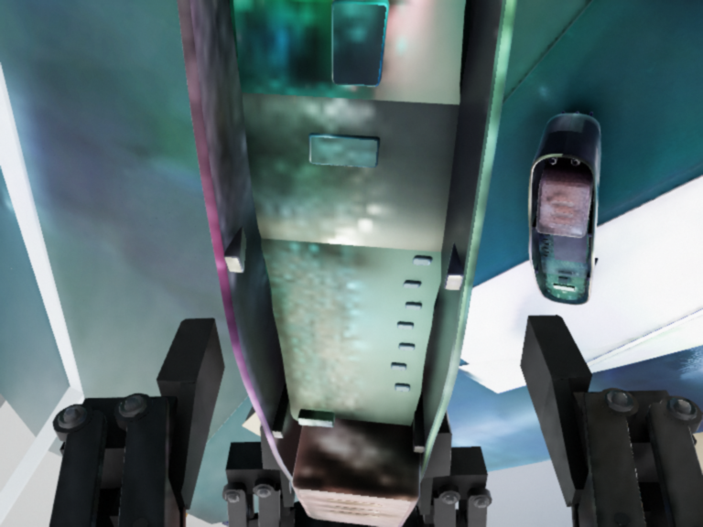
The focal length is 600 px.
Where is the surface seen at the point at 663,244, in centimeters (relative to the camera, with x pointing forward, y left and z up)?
(42.9, -22.4, 1.3)

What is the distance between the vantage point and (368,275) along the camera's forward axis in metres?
0.113

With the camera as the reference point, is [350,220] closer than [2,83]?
Yes

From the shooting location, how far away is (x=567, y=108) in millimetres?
368

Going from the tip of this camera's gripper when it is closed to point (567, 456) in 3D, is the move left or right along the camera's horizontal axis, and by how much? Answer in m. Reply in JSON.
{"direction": "right", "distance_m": 0.035}

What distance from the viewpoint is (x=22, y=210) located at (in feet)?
2.632

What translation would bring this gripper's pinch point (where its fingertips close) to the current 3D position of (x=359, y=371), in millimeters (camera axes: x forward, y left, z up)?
(1, 3, -6)

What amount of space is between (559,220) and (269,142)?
1.001ft

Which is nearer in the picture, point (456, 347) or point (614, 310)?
point (456, 347)

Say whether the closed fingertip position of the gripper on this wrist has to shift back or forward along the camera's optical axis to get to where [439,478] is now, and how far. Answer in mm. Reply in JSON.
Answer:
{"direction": "forward", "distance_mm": 50}

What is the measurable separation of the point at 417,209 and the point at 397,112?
0.057ft

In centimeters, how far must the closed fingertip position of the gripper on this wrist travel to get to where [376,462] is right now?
3.2

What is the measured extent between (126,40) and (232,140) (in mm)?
438

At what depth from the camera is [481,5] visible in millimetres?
75

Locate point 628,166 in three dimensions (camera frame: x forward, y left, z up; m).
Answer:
(0.388, -0.180, 0.063)

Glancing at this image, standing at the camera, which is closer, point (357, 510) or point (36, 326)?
point (357, 510)

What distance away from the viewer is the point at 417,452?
14.7 cm

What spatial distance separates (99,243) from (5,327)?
2.558 ft

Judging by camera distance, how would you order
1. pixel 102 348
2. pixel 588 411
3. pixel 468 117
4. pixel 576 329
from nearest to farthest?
pixel 468 117 → pixel 588 411 → pixel 576 329 → pixel 102 348

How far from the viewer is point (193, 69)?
0.077 meters

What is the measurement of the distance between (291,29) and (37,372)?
193.1 centimetres

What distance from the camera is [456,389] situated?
773 mm

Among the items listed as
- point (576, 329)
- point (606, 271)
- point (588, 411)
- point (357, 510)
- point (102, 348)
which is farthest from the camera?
point (102, 348)

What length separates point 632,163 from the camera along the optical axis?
384 millimetres

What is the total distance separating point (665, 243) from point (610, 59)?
0.525ft

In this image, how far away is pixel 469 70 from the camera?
0.265 ft

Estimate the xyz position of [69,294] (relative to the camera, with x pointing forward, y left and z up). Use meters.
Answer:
(1.044, 0.494, -0.054)
